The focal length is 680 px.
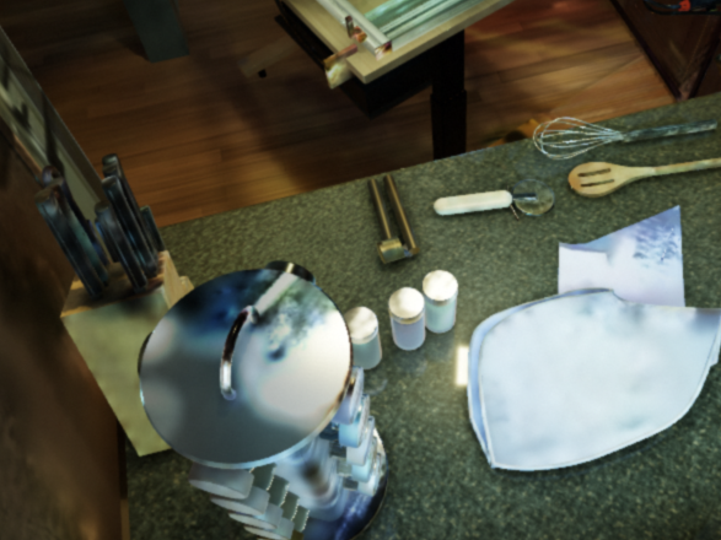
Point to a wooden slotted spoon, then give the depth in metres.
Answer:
(620, 173), 0.966 metres

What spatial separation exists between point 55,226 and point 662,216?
2.514 ft

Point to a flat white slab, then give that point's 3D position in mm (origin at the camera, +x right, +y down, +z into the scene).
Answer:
[601, 385], at (285, 138, 794)

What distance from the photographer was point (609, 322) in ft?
2.754

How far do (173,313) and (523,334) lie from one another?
470 millimetres

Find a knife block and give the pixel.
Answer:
[141, 263]

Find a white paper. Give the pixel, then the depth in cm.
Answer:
[625, 253], 91.0 cm

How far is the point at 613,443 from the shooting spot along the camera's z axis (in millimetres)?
748

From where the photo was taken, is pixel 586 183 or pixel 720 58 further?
pixel 720 58

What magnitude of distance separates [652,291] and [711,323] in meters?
0.120

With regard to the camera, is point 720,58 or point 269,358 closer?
point 269,358

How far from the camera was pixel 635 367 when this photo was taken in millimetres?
799

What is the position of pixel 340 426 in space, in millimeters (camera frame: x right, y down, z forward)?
(-16, 129, 557)

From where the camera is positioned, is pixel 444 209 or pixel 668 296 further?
pixel 444 209

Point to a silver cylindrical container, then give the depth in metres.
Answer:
[278, 329], 0.520 metres

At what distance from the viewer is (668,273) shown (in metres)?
0.888

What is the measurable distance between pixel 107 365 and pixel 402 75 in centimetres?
136.9

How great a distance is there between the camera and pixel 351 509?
0.749 meters

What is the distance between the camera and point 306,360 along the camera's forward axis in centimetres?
50.6

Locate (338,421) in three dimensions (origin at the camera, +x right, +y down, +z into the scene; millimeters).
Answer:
(-17, 116, 516)

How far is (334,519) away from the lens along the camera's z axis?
0.739 metres

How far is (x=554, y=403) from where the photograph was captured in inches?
31.13
